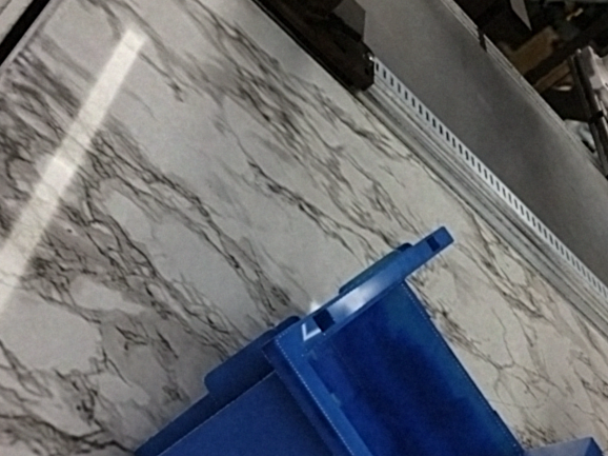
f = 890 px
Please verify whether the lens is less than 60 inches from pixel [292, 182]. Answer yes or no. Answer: yes
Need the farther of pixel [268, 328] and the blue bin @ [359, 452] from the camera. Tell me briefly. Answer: The farther one is pixel [268, 328].
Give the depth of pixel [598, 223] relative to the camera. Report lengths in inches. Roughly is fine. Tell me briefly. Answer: Close to 48 inches.
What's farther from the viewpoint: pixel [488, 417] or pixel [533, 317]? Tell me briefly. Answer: It would be pixel [533, 317].
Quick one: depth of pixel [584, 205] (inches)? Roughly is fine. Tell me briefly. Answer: Approximately 48 inches.
